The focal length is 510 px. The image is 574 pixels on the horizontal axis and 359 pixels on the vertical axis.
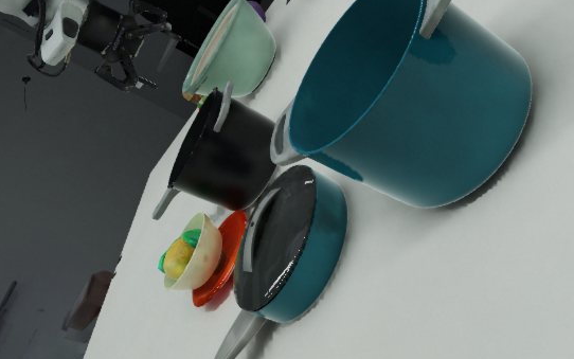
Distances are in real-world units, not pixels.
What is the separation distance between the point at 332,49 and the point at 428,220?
0.394 feet

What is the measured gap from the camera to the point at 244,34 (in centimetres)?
67.1

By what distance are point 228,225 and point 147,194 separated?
25.29 inches

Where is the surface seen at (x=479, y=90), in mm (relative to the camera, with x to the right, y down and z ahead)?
(89, -42, 234)

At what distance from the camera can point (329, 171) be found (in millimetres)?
422

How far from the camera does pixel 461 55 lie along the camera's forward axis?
0.229 metres

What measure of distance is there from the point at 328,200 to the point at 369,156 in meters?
0.118

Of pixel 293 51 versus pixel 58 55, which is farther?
pixel 58 55

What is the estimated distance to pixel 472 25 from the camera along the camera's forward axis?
243mm

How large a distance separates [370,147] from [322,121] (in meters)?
0.084

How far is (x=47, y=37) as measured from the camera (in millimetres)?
719

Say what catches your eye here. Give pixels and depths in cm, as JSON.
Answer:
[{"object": "teal pot", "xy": [408, 111], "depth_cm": 22.6}, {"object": "mint green bowl", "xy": [244, 34], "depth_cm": 67.1}, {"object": "teal frying pan", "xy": [326, 210], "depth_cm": 35.4}, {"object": "small cream bowl", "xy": [208, 253], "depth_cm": 50.6}, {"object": "black pot", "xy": [226, 141], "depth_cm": 50.0}, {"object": "pan lid", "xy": [276, 239], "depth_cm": 35.9}]

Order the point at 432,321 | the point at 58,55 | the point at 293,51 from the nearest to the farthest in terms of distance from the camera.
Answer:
the point at 432,321, the point at 293,51, the point at 58,55

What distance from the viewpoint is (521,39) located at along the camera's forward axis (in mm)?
282

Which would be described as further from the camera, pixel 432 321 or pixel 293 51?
pixel 293 51

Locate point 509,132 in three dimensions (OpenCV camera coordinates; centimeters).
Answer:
(10.7, -2.4, 24.5)

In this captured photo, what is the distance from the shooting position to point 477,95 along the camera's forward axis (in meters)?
0.234

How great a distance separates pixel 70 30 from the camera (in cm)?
70.8
